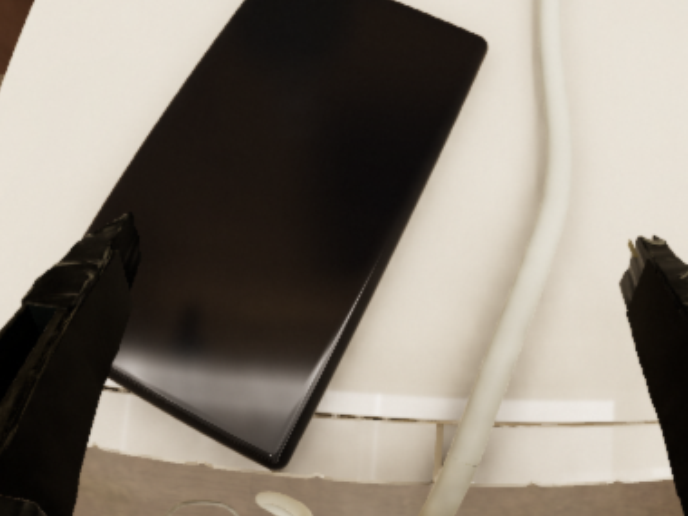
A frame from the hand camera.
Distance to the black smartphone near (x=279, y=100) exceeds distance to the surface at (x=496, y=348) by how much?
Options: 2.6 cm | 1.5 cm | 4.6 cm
2.6 cm
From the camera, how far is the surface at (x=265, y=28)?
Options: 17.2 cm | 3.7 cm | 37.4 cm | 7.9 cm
17.2 cm
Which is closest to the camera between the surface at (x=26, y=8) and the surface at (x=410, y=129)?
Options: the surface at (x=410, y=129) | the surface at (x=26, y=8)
the surface at (x=410, y=129)
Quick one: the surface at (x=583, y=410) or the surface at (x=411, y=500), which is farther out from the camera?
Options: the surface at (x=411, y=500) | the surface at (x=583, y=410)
the surface at (x=411, y=500)
